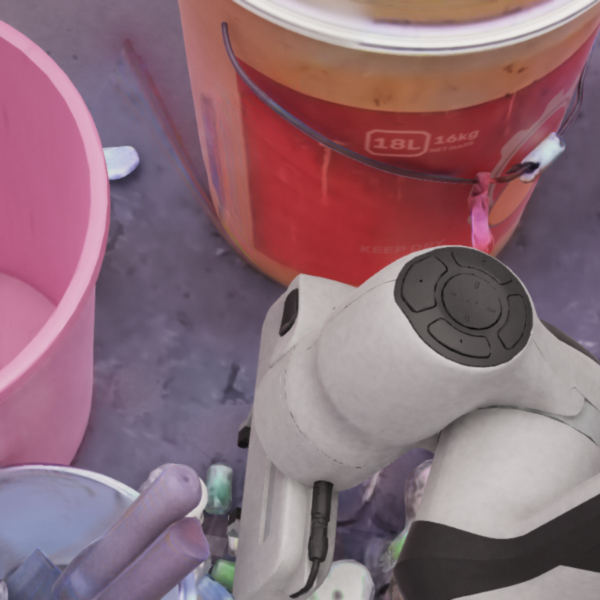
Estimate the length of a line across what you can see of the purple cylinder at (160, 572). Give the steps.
Real span ≈ 2.5 cm
Edge pixels: (143, 554), (174, 587)
Span in the image = √((174 − 143)² + (587 − 554)²) = 45 px
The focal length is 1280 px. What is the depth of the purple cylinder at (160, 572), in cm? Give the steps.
Depth = focal length × real span ÷ span in the image = 1280 × 2.5 ÷ 45 = 71.1 cm
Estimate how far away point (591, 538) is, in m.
0.574
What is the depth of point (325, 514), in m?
0.727
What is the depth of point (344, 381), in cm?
66.0
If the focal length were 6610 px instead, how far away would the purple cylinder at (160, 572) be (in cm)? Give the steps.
Depth = focal length × real span ÷ span in the image = 6610 × 2.5 ÷ 45 = 367.2 cm
